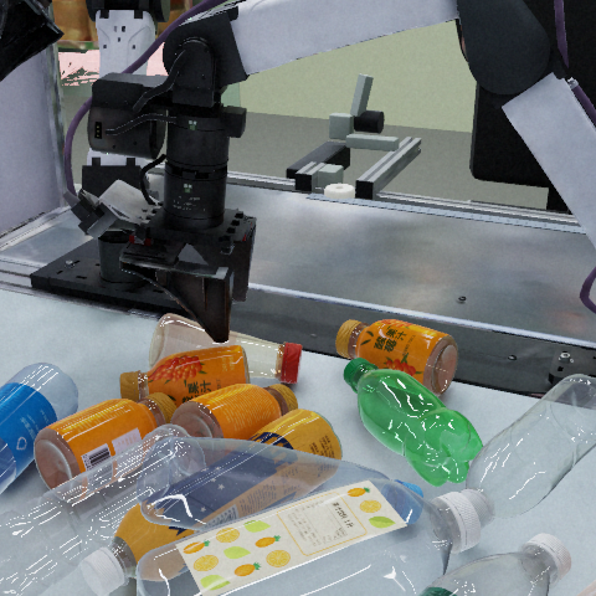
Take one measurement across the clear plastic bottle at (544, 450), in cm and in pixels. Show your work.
Physical size ≈ 5.7 cm
Edge pixels: (516, 419), (566, 474)
Size in the image = sqrt((566 - 516)^2 + (474 - 419)^2) = 74 px
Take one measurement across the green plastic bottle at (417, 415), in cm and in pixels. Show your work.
Physical size ≈ 6.2 cm
Edge pixels: (388, 449), (435, 394)
Size in the image = sqrt((435 - 388)^2 + (449 - 394)^2) = 72 px
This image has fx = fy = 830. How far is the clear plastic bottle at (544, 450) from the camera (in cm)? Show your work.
Distance from the camera = focal length * physical size / size in the image = 830 * 5.7 / 74 = 63.9 cm
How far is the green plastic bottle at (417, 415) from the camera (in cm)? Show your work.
Distance from the camera = focal length * physical size / size in the image = 830 * 6.2 / 72 = 71.5 cm
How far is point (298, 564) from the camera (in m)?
0.500
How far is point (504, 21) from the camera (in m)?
0.642
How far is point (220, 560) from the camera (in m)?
0.501
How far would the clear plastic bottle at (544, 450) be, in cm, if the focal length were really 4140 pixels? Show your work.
Distance from the camera = focal length * physical size / size in the image = 4140 * 5.7 / 74 = 318.9 cm
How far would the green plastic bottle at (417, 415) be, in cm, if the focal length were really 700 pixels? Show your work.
Distance from the camera = focal length * physical size / size in the image = 700 * 6.2 / 72 = 60.3 cm
